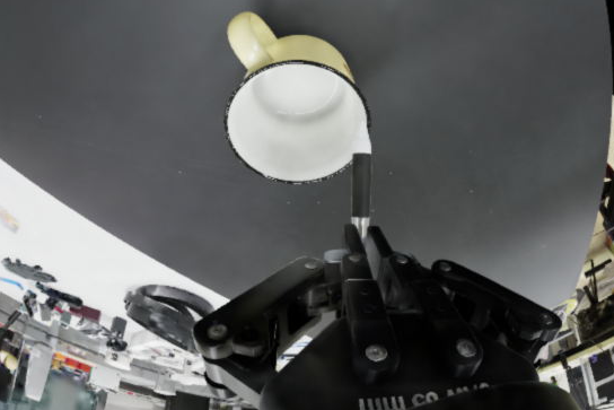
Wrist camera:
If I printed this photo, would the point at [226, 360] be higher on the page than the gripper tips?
No.
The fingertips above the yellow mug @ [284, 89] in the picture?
No.
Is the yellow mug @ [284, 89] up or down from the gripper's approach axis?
Up.
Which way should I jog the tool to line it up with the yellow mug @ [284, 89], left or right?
Left.
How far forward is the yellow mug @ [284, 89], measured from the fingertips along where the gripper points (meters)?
0.12 meters.
